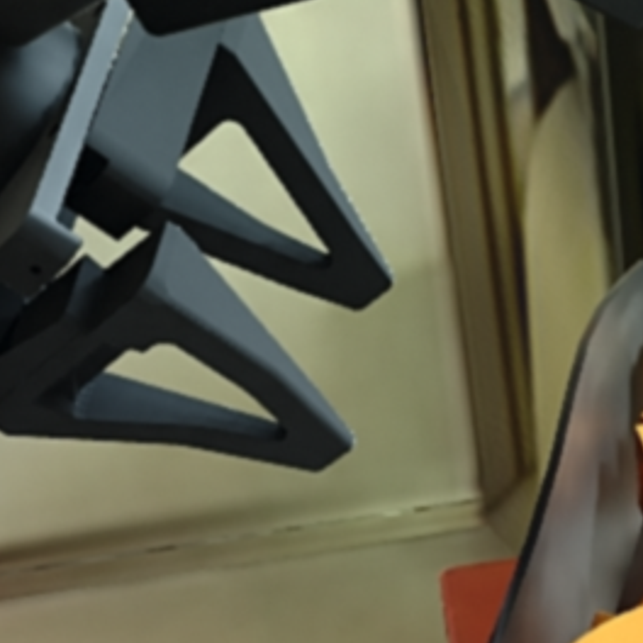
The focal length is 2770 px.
Operator: If I'm looking through this camera, how far away is point x=120, y=122? Round it.
Robot: 59cm
Operator: Tell me the distance from the viewpoint to point x=573, y=478. Round it.
Robot: 92cm
Operator: is point x=140, y=118 closer than 30cm to the camera
Robot: no
Operator: Is point x=585, y=527 nearer to the camera than point x=295, y=110, or the other way round?
Robot: point x=295, y=110
Operator: How far into the scene is point x=3, y=364, counting from the camera? Round it.
Robot: 60cm
Operator: dist point x=585, y=527 to point x=3, y=364? Round it.
Robot: 38cm
